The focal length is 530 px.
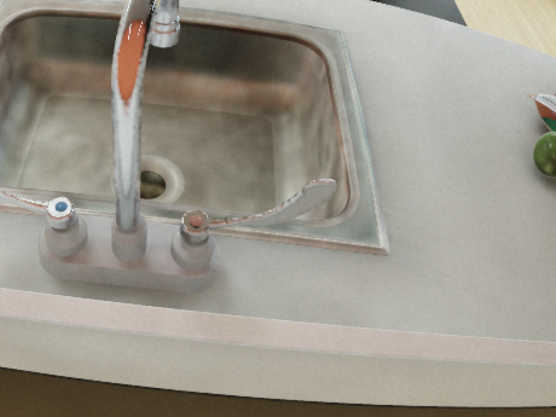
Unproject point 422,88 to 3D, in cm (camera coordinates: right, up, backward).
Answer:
(19.5, 15.9, -67.8)

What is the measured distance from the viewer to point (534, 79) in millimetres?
791

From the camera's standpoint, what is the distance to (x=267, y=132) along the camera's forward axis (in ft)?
2.372

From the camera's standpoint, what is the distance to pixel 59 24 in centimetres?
63.7

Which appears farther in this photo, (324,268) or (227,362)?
(324,268)

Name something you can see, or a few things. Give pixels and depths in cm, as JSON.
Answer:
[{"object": "faucet spout", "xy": [157, 5], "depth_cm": 26.3}, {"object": "faucet handle", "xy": [193, 225], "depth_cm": 38.6}, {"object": "green lime", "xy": [545, 157], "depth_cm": 60.9}]

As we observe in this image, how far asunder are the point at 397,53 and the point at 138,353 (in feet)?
1.865

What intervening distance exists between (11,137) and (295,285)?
41.9 cm

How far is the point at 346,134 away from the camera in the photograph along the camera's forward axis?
0.583m

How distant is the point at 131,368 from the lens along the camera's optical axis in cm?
33.7

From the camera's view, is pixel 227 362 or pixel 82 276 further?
pixel 82 276

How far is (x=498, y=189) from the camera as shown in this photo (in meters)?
0.599

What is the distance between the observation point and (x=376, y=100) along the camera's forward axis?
2.086ft

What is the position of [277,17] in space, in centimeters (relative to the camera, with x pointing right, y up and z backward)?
(0.6, 26.4, -70.1)

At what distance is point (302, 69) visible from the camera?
0.713m

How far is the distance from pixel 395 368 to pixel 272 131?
452 millimetres

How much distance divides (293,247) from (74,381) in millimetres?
223
